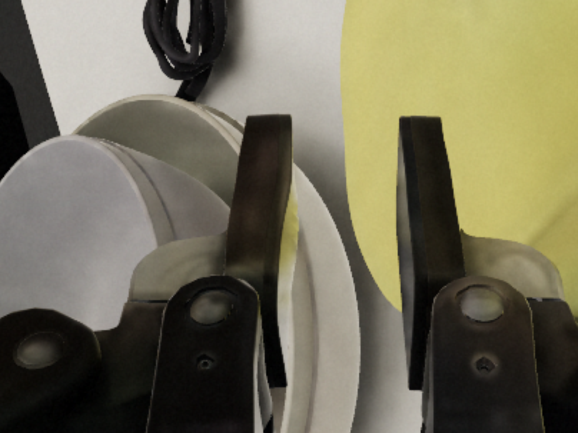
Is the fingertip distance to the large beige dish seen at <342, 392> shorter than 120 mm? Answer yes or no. no
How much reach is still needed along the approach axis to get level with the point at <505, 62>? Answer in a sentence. Along where the gripper points, the separation between its tips and the point at <505, 62> is 55 mm.
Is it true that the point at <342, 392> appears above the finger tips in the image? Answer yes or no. No.
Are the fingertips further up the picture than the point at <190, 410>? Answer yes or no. Yes.
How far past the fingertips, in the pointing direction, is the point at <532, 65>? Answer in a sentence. The approach depth from the fingertips to the point at <532, 65> is about 47 mm.
